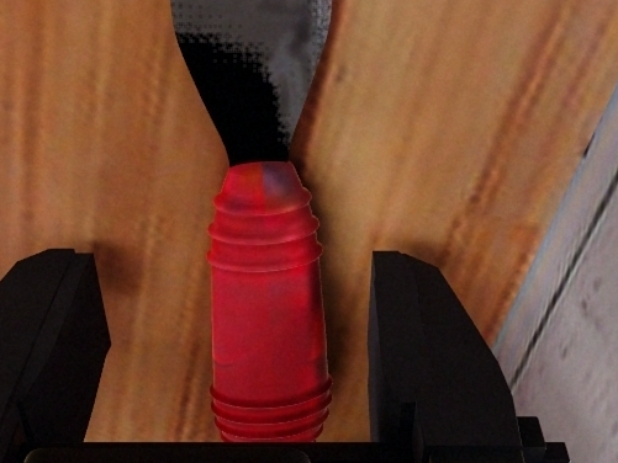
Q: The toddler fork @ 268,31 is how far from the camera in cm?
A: 13.3
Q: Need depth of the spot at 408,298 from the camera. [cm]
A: 13.2
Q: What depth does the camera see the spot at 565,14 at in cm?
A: 13.7
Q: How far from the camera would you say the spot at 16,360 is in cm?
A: 12.2
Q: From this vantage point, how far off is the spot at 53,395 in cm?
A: 12.6
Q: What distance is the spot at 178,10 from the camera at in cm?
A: 12.9
